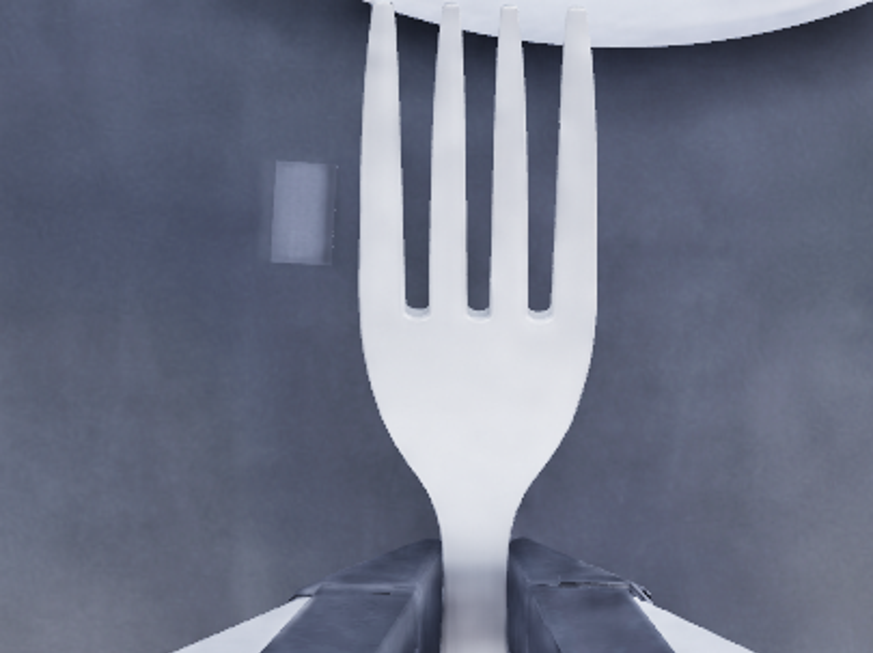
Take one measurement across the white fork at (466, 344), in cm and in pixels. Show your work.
True size ≈ 2.6 cm
Endpoints: (362, 344), (592, 344)
Apparent size = 592 - 362 = 230 px
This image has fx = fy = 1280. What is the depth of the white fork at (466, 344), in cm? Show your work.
Distance from the camera = focal length * true size / apparent size = 1280 * 2.6 / 230 = 14.5 cm
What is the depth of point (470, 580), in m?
0.154
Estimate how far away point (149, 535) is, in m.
0.242
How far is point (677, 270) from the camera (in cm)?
24.5
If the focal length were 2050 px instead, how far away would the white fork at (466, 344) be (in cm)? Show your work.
Distance from the camera = focal length * true size / apparent size = 2050 * 2.6 / 230 = 23.2 cm
